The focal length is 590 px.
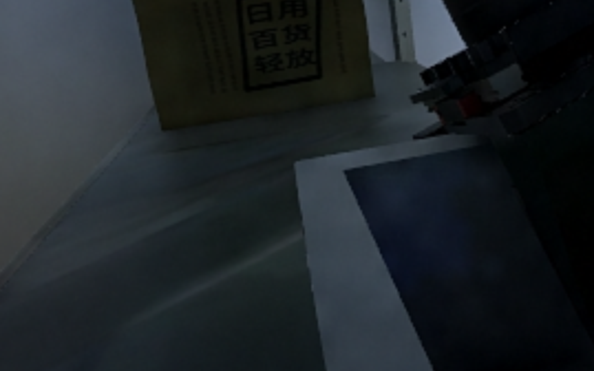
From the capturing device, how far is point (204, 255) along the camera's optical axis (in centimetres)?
35.1

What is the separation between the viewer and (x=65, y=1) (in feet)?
3.050

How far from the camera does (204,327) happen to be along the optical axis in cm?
27.7

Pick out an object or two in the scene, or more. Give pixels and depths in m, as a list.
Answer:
- brown box (244,47): 0.660 m

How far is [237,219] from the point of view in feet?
1.292

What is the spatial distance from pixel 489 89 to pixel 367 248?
0.201 ft

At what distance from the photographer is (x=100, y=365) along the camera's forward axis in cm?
26.7

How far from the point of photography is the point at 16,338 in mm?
303

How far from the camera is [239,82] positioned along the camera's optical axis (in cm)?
67.4

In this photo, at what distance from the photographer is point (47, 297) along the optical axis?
339 millimetres

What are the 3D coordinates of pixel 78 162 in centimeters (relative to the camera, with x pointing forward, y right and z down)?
(100.9, -33.6, -4.2)

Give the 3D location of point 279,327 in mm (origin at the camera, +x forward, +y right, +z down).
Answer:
(264, -5, 60)
